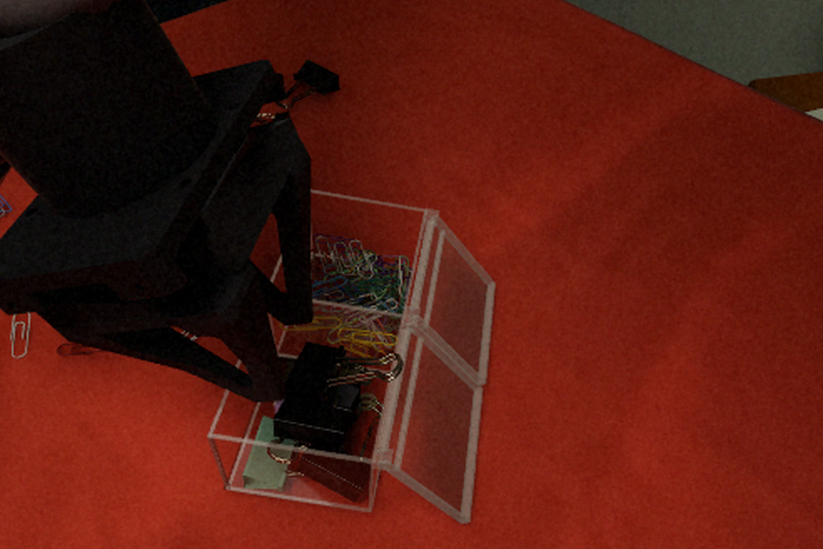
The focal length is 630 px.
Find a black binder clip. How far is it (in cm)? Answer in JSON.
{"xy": [319, 424], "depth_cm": 28.0}
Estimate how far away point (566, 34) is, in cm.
61.3
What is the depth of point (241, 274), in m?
0.19
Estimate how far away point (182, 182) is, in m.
0.18
